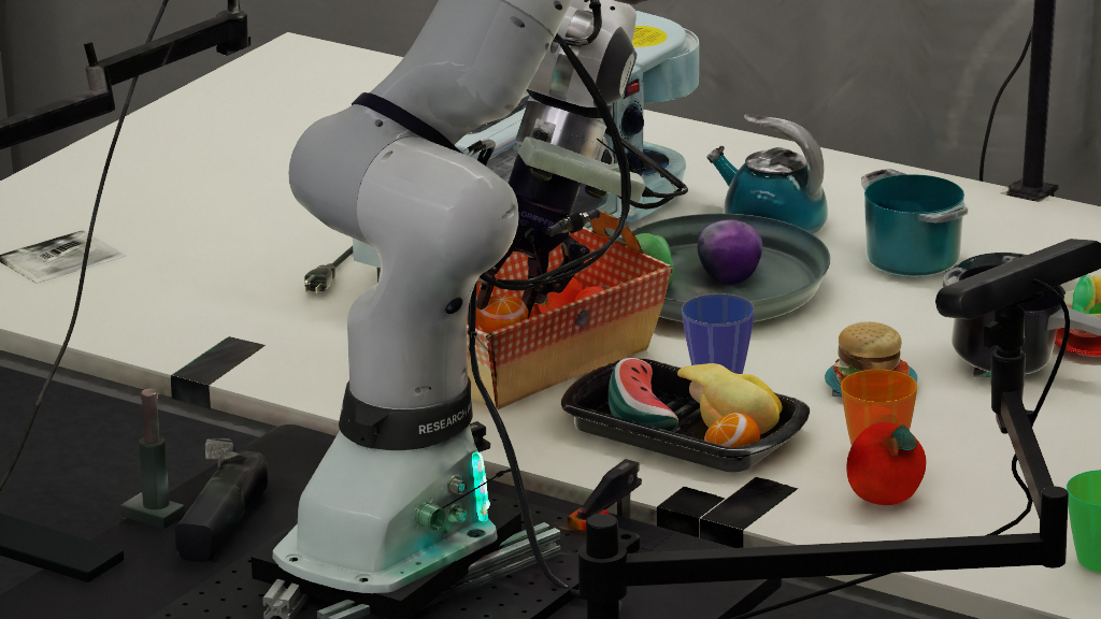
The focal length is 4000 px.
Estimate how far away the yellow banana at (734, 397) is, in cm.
421.7
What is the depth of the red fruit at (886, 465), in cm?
400.0
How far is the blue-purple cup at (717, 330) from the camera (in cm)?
417.6
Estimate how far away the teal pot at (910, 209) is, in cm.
445.4
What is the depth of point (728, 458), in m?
4.069
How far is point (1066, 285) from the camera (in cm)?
448.3
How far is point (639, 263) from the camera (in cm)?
434.2
